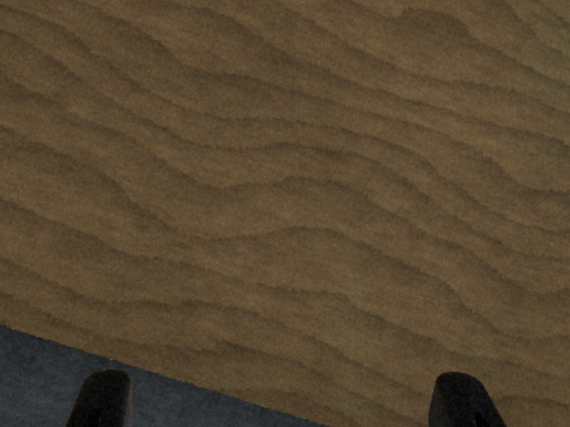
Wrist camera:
**Tell me how far into the scene the spot at pixel column 539, row 260 sits, measured from the camera.**
7.1 inches

**How far is the spot at pixel column 351, row 31 to the spot at pixel column 40, row 41?**
2.0 inches

**Can you tell how far the spot at pixel column 351, row 31 is from the camera?**
6.5 inches

**From the camera's point of view, is the spot at pixel column 321, row 77 more than 8.7 inches away? Yes or no?**
no

**closest to cam between the spot at pixel column 40, row 41 and the spot at pixel column 465, row 360?**
the spot at pixel column 40, row 41

**What's the distance from my viewpoint to the spot at pixel column 358, row 245?**
6.7 inches

**How far off is the spot at pixel column 405, row 118 from whoever took this picture?**
6.7 inches

